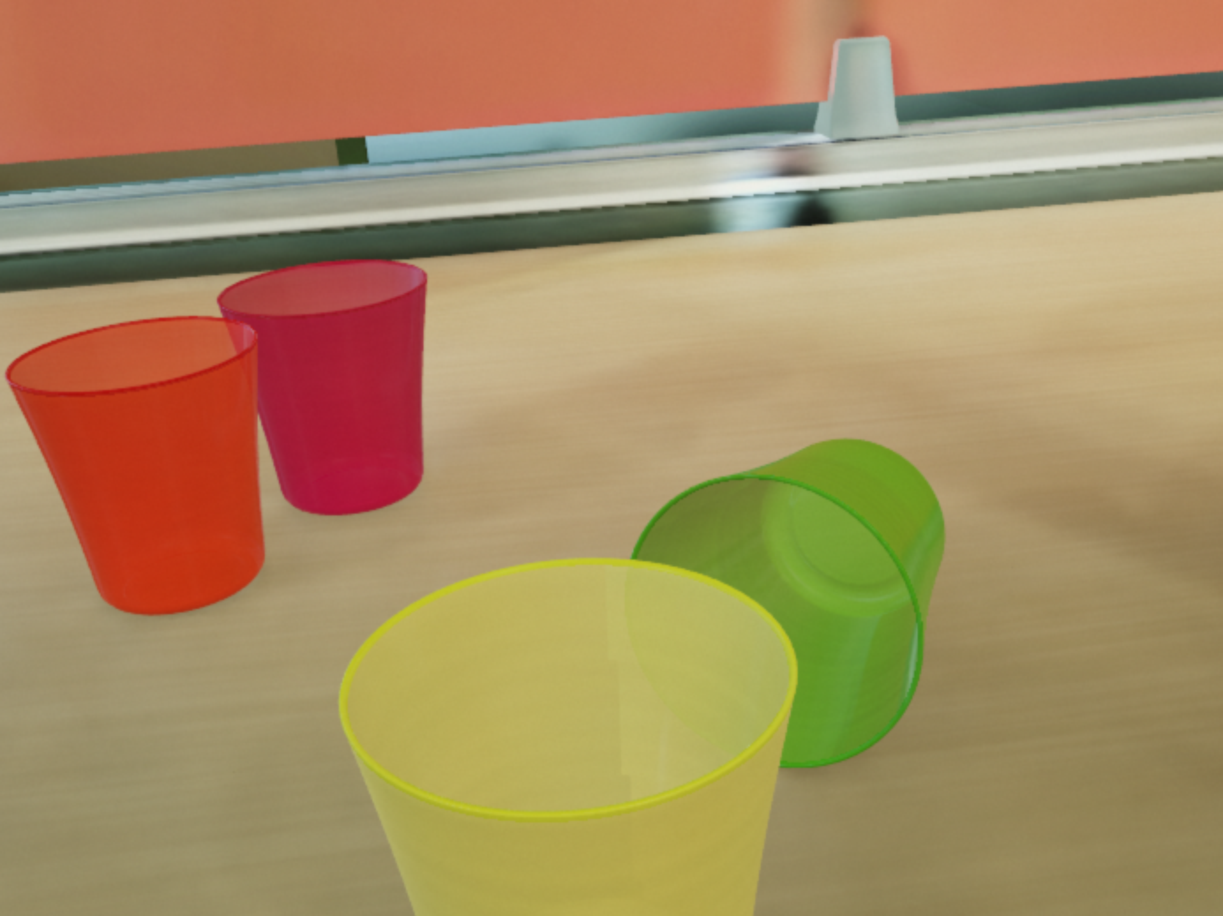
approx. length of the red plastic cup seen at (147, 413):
0.103 m.
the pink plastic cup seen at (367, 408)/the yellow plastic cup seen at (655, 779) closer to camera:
The yellow plastic cup.
